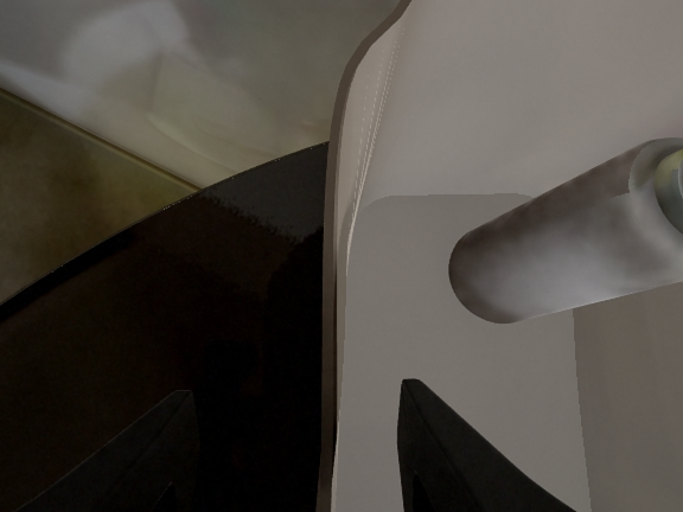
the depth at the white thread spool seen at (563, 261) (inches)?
About 6.2 inches.
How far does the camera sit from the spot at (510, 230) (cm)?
About 18.1 centimeters.
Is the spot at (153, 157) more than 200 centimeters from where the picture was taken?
No.
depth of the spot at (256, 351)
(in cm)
About 21.1 centimeters.
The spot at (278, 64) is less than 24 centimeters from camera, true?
No.
